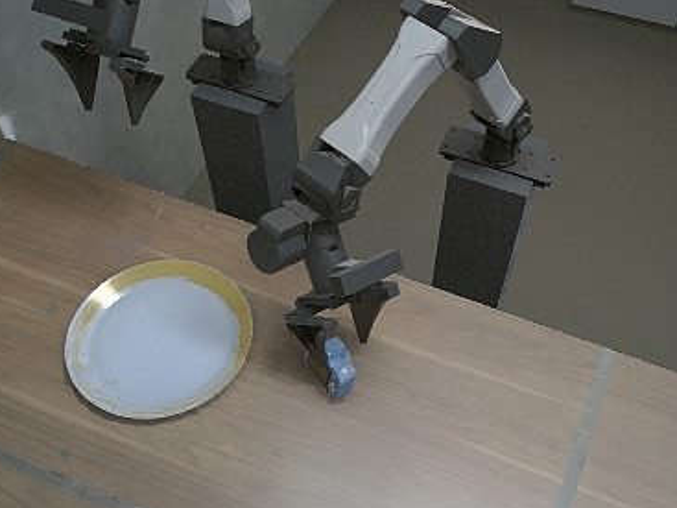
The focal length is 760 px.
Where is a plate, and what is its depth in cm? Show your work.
Pixel: (198, 337)
Endpoints: (68, 369), (248, 309)
Apparent size = √((248 - 68)² + (369 - 309)²) = 190 px
True size ≈ 25.9 cm
Depth = focal length · true size / apparent size = 760 · 25.9 / 190 = 103.6 cm
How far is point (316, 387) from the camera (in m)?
1.047
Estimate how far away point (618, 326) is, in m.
2.139
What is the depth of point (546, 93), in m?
2.701
